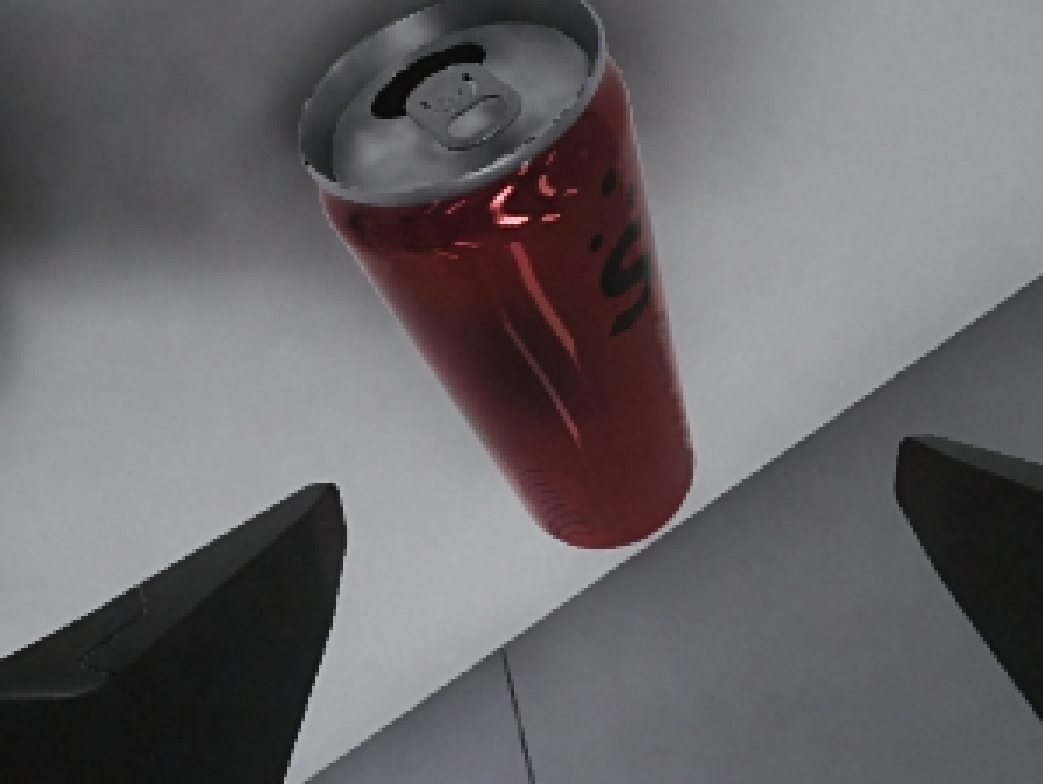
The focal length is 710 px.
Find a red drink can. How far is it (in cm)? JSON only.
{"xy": [491, 274], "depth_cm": 11.5}
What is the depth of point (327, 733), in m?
0.48
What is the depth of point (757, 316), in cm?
23.6
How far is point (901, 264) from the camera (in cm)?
23.4
